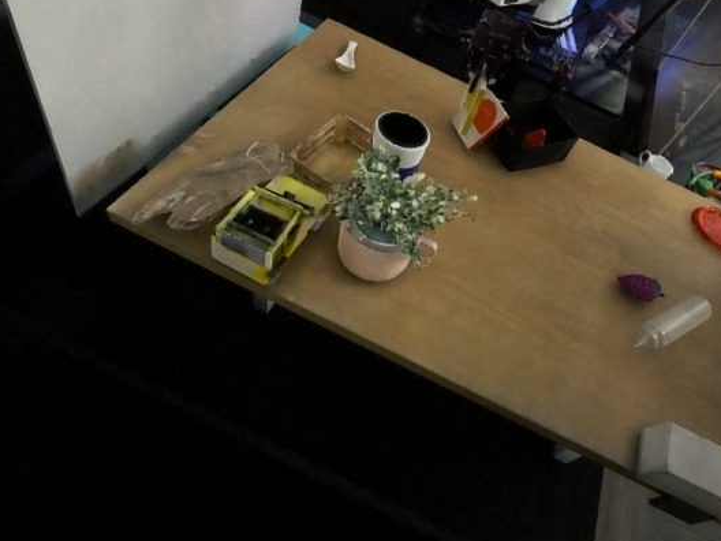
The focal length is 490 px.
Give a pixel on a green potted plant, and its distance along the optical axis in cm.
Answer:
(391,228), 68.4 cm

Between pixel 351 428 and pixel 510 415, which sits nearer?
pixel 510 415

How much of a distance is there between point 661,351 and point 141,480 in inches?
47.21

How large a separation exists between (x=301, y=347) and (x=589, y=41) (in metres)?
1.25

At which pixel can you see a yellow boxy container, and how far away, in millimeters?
[262,257], 683 millimeters

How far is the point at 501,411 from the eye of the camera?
28.46 inches

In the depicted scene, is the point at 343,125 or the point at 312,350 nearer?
the point at 343,125

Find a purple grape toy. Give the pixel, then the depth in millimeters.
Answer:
[630,283], 858 millimeters

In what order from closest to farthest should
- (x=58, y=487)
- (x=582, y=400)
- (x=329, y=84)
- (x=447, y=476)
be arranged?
1. (x=582, y=400)
2. (x=329, y=84)
3. (x=58, y=487)
4. (x=447, y=476)

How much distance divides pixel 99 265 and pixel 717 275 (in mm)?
1628

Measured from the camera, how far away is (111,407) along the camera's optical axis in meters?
1.33

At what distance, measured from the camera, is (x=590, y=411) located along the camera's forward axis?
0.73 meters

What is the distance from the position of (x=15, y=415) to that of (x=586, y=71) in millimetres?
1727

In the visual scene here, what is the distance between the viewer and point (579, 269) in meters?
0.90

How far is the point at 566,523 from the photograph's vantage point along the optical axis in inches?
52.44

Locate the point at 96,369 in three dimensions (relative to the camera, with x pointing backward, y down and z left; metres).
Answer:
(-1.379, 0.268, 0.700)

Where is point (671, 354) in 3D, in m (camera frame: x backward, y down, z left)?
(-0.821, 0.148, -0.547)

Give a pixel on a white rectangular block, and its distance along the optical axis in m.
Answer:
(695,474), 0.636 m

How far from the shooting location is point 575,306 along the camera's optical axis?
0.84 m

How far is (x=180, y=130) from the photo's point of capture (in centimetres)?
106.1

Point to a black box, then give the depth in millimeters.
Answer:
[534,108], 1100 millimeters

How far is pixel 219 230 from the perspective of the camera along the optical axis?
68.3cm

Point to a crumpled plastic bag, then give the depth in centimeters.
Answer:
[205, 186], 77.6 centimeters
